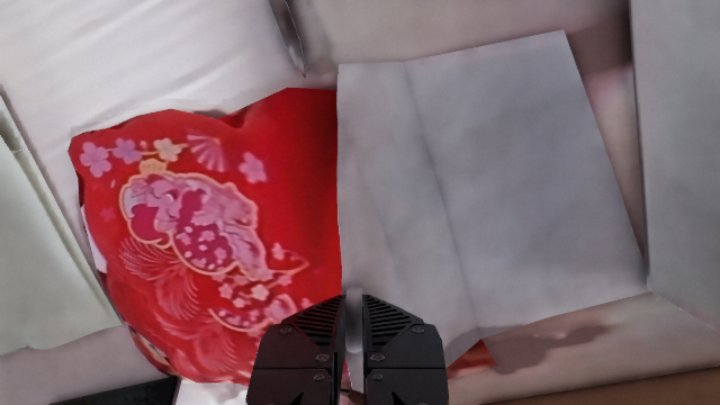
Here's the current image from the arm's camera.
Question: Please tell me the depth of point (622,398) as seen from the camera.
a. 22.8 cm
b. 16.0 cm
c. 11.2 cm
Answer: a. 22.8 cm

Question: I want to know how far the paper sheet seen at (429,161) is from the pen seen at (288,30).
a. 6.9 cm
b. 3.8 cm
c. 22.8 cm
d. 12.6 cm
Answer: d. 12.6 cm

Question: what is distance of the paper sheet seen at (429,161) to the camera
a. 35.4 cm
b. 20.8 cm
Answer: b. 20.8 cm

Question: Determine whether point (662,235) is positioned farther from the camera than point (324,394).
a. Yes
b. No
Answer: a. Yes

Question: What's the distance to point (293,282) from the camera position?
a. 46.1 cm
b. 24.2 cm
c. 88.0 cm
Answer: b. 24.2 cm

